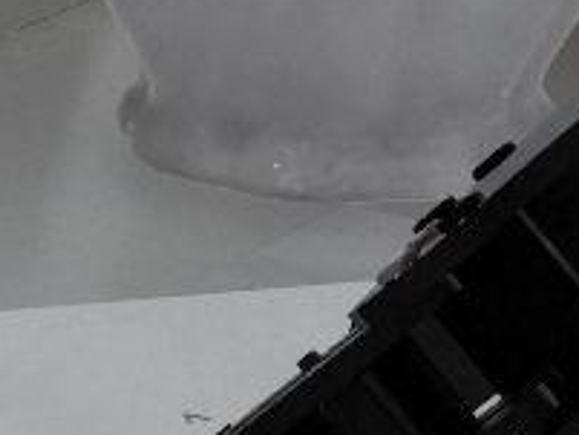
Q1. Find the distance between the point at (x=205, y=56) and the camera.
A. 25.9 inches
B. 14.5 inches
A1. A.

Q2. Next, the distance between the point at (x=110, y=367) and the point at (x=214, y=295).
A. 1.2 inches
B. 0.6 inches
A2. A.

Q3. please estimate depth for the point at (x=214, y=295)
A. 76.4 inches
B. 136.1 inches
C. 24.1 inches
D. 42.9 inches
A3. C.

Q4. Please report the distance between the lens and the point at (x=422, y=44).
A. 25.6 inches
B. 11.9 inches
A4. A.

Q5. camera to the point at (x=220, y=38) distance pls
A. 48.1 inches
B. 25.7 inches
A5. B.

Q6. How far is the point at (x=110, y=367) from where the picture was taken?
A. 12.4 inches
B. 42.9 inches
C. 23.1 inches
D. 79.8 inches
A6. C.

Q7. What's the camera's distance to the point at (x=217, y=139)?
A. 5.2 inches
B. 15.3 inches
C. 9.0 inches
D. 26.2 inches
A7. D.

